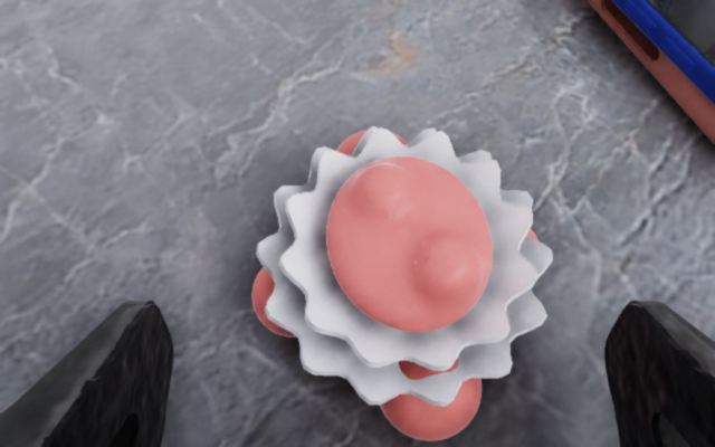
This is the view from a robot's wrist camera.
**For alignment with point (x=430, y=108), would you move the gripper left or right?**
Should be right.

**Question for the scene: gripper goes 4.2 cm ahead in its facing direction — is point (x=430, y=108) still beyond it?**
yes

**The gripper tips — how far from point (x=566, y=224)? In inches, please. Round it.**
My estimate: 2 in.

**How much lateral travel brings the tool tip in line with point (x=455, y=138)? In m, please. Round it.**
0.02 m to the right, more or less.

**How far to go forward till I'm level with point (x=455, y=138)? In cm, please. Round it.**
6 cm in the pointing direction.

